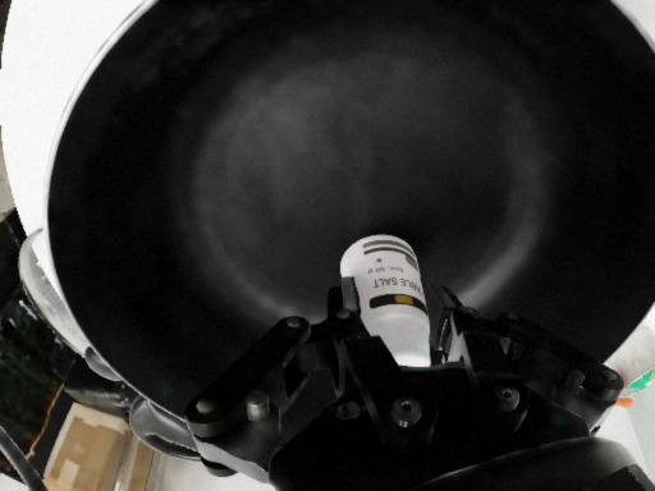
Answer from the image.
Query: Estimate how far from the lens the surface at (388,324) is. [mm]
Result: 134 millimeters
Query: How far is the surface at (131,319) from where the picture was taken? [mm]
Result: 133 millimeters
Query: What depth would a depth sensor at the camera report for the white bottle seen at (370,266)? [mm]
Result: 158 millimeters
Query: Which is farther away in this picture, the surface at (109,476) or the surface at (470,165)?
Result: the surface at (109,476)
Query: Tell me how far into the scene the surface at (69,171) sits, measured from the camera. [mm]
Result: 69 millimeters
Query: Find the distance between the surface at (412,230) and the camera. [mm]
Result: 193 millimeters
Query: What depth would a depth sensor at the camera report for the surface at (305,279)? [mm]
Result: 218 millimeters
